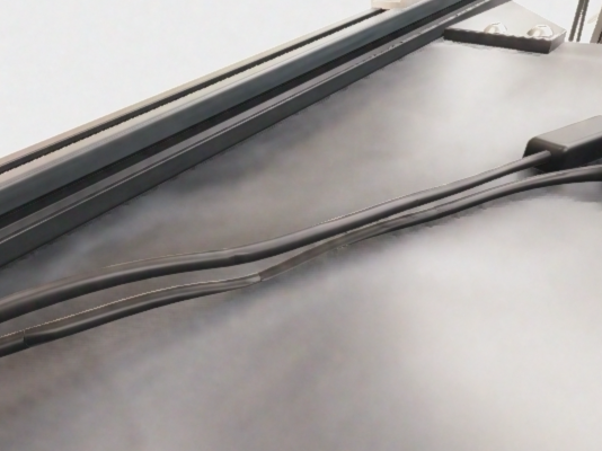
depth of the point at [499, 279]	7.2 cm.
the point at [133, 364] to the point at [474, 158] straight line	9.8 cm.
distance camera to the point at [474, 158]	10.3 cm.
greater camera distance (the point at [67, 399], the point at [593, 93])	The point at [593, 93].
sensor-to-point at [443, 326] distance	6.6 cm.
